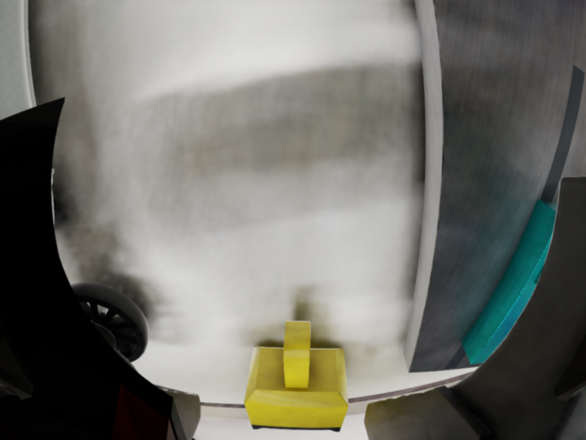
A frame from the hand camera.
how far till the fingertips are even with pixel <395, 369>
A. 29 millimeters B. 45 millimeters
B.
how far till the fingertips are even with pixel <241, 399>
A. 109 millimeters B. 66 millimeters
B.
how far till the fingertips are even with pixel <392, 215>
6 millimeters
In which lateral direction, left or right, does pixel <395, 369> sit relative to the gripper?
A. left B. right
B.
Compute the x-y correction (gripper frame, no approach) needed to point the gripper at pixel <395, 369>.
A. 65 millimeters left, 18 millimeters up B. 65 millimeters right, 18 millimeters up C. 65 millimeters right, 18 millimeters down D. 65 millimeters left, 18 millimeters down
C.
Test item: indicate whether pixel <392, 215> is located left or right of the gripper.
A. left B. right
B.
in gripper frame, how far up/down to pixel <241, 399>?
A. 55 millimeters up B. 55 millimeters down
B.
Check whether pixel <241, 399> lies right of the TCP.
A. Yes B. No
B.
